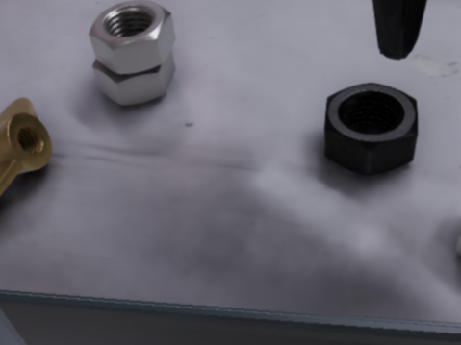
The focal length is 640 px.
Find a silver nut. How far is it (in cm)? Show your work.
Location: (148, 41)
Edge pixels: (92, 46), (174, 26)
Size in the image = √((174 - 92)² + (46 - 26)²) = 84 px
Real size ≈ 2.7 cm
Distance from the camera = focal length × real size / size in the image = 640 × 2.7 / 84 = 20.6 cm
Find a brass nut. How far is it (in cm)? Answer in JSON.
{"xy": [23, 134], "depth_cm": 19.3}
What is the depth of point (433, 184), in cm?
16.6
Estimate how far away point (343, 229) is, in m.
0.162
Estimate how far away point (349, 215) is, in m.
0.164
